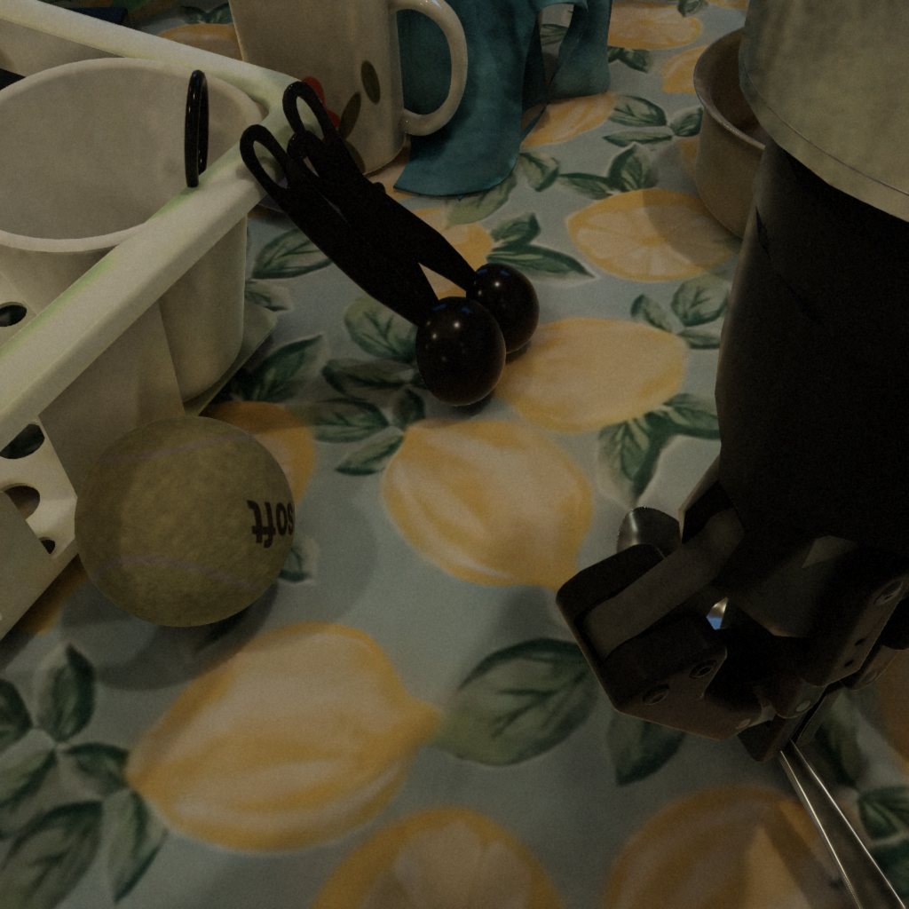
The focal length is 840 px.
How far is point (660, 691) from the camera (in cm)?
15.4
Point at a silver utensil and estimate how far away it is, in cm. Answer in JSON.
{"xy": [802, 771], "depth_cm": 22.6}
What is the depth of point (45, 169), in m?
0.317
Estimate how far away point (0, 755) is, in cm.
25.9
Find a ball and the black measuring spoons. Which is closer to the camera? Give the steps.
Ball: at (150, 525), depth ~ 23.7 cm
Black measuring spoons: at (509, 304), depth ~ 34.5 cm
Depths: 23.7 < 34.5
Closer to the camera: ball
